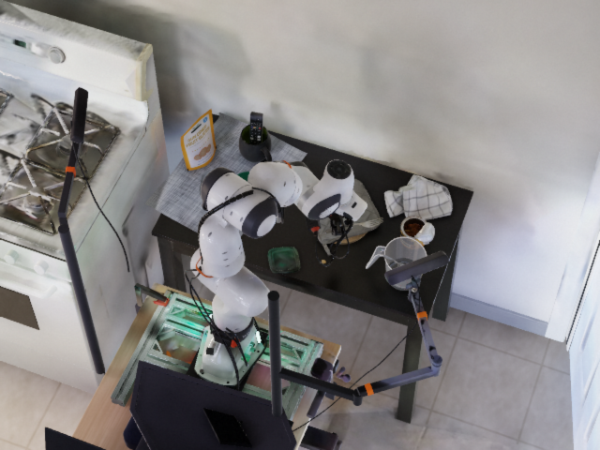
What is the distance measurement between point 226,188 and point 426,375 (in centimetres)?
70.8

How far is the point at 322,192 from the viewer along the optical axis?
382.3cm

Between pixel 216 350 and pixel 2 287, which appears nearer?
pixel 216 350

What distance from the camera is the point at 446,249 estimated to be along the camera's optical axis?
13.987ft

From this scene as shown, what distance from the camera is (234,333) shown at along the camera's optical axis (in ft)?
12.821

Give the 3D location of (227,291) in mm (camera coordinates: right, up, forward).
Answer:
(-196, -178, 3721)

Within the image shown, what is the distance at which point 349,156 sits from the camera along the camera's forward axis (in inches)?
175.73

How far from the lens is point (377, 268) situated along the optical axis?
422.6 cm

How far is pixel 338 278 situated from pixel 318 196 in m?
0.460

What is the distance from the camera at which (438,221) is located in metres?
4.321

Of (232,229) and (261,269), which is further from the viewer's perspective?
(261,269)

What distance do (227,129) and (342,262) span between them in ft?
2.074

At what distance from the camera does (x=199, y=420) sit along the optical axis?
379.9 cm

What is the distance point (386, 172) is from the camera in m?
4.426

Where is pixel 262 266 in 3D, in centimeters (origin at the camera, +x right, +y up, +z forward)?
(-11.6, -12.8, 423.1)

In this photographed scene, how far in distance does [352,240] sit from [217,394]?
2.356 ft

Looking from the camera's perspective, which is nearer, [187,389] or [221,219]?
[221,219]

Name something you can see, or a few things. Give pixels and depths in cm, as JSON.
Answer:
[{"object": "white checked cloth", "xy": [432, 202], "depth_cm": 430.5}]
